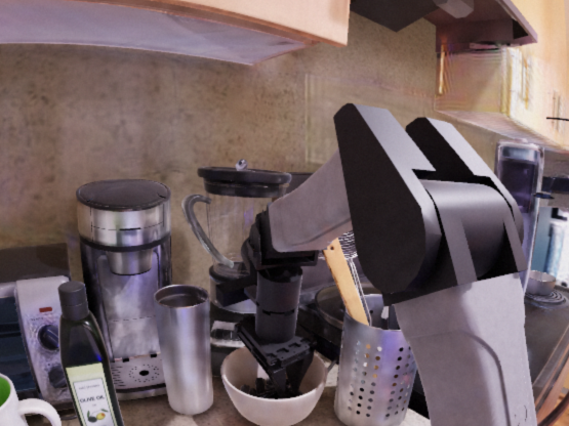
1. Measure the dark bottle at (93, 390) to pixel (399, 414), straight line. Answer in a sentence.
It's about 40.8 centimeters.
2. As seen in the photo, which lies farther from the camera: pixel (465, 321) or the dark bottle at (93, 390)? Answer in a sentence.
The dark bottle at (93, 390) sits farther back.
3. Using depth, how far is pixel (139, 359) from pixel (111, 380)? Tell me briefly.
Looks like 26.8 centimeters.
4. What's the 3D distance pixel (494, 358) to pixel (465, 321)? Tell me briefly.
About 2.8 centimeters apart.
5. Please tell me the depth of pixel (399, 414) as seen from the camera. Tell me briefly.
Depth: 45.3 centimeters.
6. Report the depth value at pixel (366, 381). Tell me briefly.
Somewhere near 44.1 centimeters.
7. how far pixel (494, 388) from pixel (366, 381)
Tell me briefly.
~32.8 centimeters
